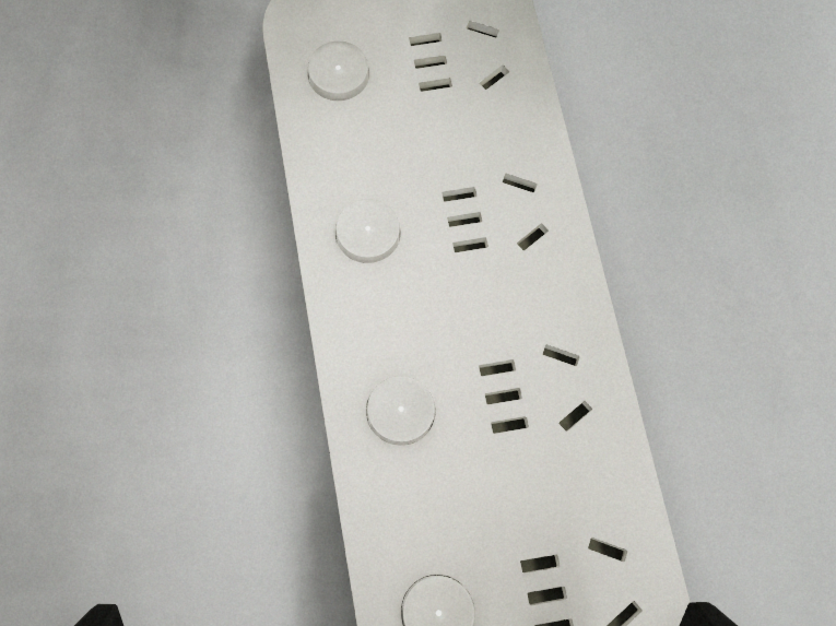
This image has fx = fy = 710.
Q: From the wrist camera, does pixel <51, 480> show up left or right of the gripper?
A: left
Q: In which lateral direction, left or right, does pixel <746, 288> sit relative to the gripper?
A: right
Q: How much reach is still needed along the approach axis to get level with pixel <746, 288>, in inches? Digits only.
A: 4.0
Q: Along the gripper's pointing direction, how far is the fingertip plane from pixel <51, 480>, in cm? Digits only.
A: 6.2
